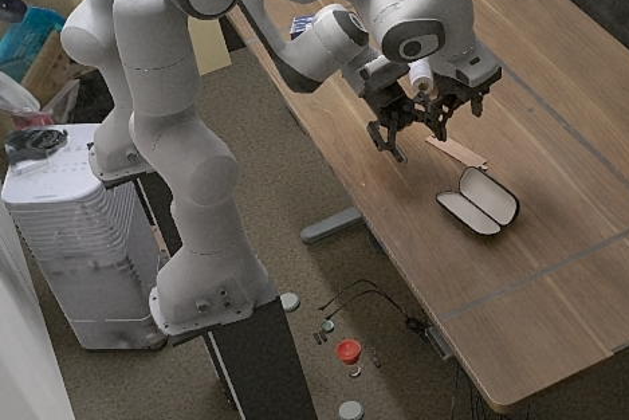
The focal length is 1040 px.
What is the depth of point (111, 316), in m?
2.921
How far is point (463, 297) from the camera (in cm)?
188.5
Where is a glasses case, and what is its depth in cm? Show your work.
Location: (500, 201)
Edge pixels: (460, 224), (498, 181)
Size in pixels = √((498 − 460)² + (224 − 181)²) = 57 px
True size ≈ 11.3 cm
Depth = focal length × true size / size in pixels = 1040 × 11.3 / 57 = 206.2 cm
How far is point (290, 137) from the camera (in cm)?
367.9
